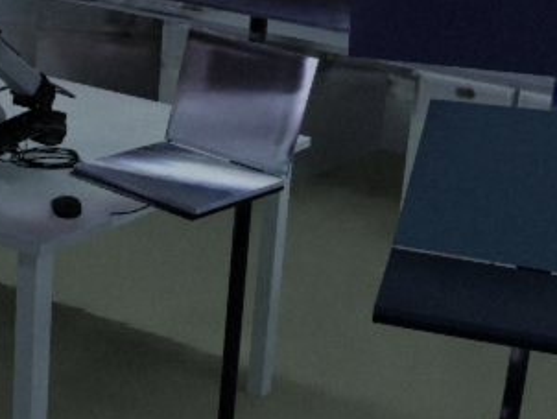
Estimate how far from the lens the spot at pixel <107, 131> is. Answer in cm. Digits only.
=> 308
Give me the depth of the laptop near <222, 115>. Answer in cm. Digits only.
=> 237
Determine the distance from the spot at pixel <305, 141> to the laptop near <222, 115>. Answer in cm. Digits only.
=> 84
